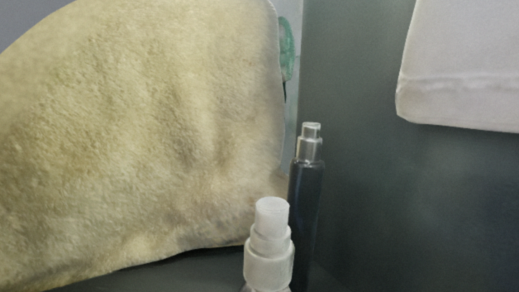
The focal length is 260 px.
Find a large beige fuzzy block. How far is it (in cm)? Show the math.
Location: (21, 163)
Opposite edges: (61, 7), (123, 267)
Apparent size = sqrt((123 - 61)**2 + (267 - 7)**2) = 267 px
Actual size ~ 25.3 cm
Depth = focal length * actual size / apparent size = 260 * 25.3 / 267 = 24.6 cm
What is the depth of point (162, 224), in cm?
28.7
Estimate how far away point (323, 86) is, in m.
0.24
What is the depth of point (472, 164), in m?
0.15
